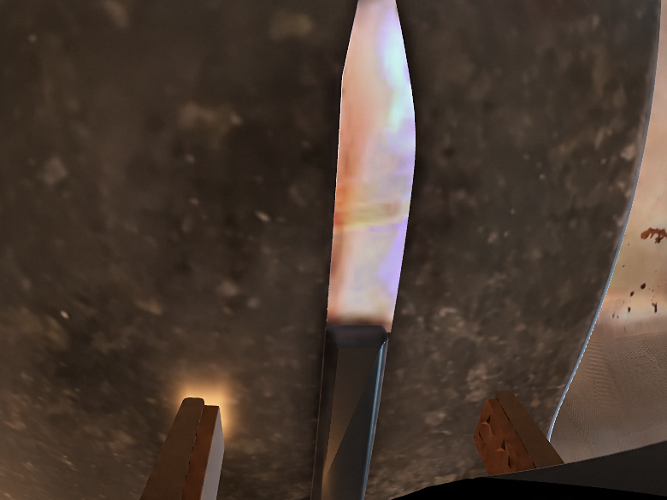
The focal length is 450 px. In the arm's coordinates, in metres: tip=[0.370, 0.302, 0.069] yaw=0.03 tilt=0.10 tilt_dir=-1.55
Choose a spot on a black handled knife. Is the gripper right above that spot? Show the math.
Black handled knife: pixel (388, 163)
Spot straight below the gripper: (346, 379)
Offset right in the image ≈ 0.005 m
Offset up in the image ≈ 0.048 m
Image right, in the arm's axes = (cos(yaw), sin(yaw)) = (cos(0.03), sin(0.03)) = (1.000, 0.030)
Image up, in the arm's axes = (-sin(yaw), cos(yaw)) = (-0.030, 1.000)
Move = offset right × image right + offset up × image up = 0.005 × (1.000, 0.030) + 0.048 × (-0.030, 1.000) = (0.004, 0.048) m
Target = tip + move = (0.370, 0.302) + (0.004, 0.048) = (0.374, 0.350) m
Length of the move = √(0.004² + 0.048²) = 0.048 m
Lined up (within 0.02 m)? 0.048 ≥ 0.02, so no
